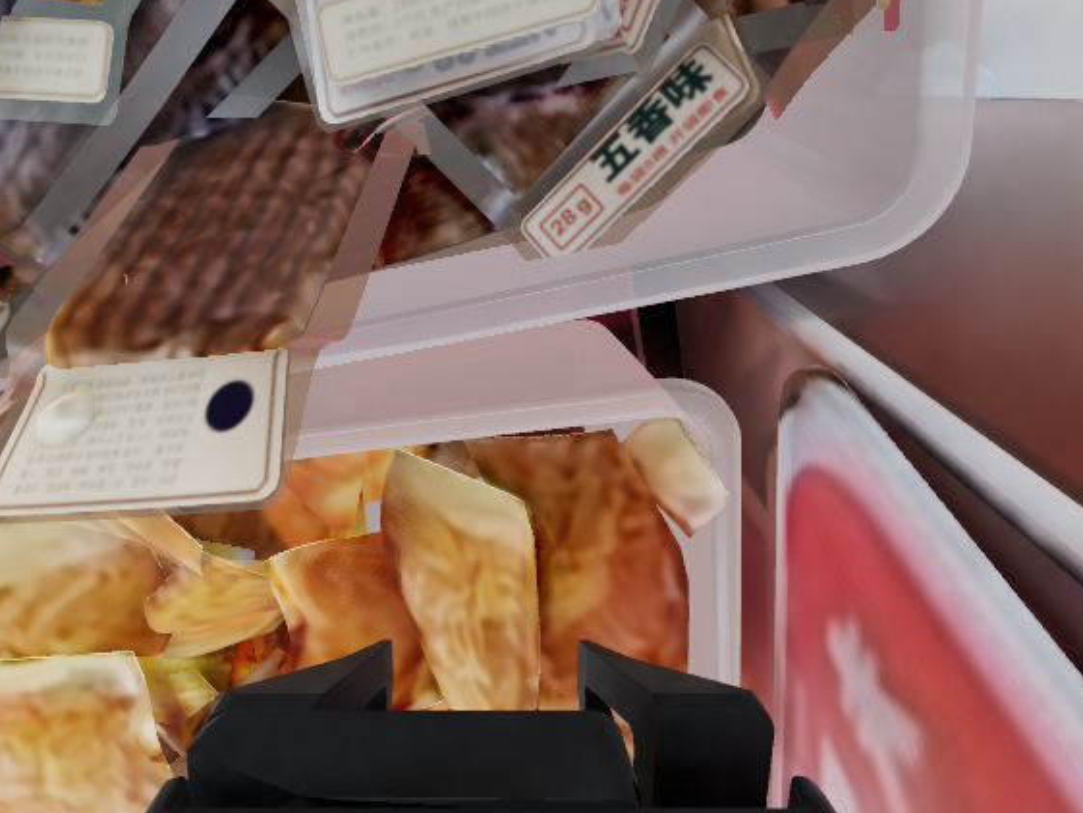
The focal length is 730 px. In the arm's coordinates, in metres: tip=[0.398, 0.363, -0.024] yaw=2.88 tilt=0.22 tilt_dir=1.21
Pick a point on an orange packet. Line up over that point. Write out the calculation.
Orange packet: at (456, 593)
Going straight down, the gripper lands at: (486, 606)
Offset right in the picture: about -0.010 m
Offset up in the picture: about -0.001 m
Picture right, in the arm's axes = (cos(yaw), sin(yaw)) = (cos(2.88), sin(2.88)) = (-0.966, 0.259)
Picture up, in the arm's axes = (-sin(yaw), cos(yaw)) = (-0.259, -0.966)
Move = offset right * picture right + offset up * picture up = -0.010 * (-0.966, 0.259) + (-0.001) * (-0.259, -0.966) = (0.010, -0.002) m
Target = tip + move = (0.398, 0.363) + (0.010, -0.002) = (0.408, 0.361) m
Length of the move = sqrt(0.010^2 + (-0.002)^2) = 0.010 m
Lined up already (within 0.02 m)? 0.010 < 0.02, so yes
